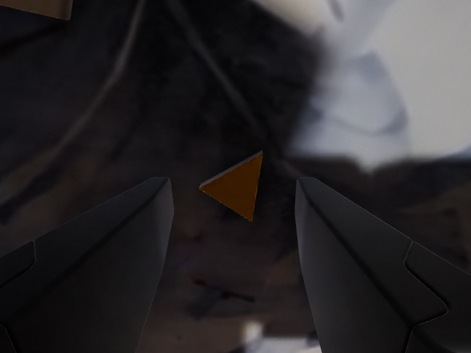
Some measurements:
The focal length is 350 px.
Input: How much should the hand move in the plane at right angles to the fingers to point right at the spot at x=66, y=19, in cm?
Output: left 4.1 cm; up 4.0 cm
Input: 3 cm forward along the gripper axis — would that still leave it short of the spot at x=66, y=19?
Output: no
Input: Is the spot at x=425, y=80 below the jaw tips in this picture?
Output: no
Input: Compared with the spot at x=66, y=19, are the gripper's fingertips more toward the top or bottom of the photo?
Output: bottom
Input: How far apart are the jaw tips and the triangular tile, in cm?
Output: ~0.8 cm
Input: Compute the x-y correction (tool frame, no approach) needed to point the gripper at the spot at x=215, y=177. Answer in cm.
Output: left 0.6 cm; up 0.0 cm
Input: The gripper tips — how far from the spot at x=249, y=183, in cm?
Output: ~0.9 cm
